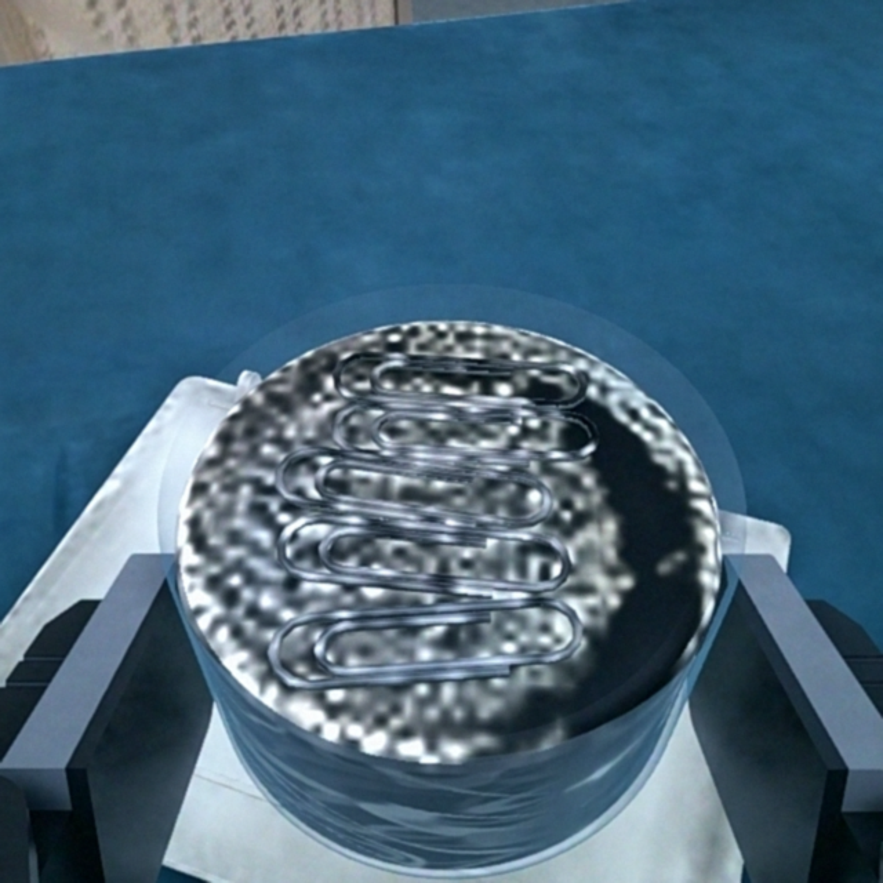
Measure the paper clip at (380, 676) for me, longest side. (in inches)

I'd guess 1.1 inches.

Give me the depth of the paper clip at (380, 676). (in inches)

Approximately 3.4 inches.

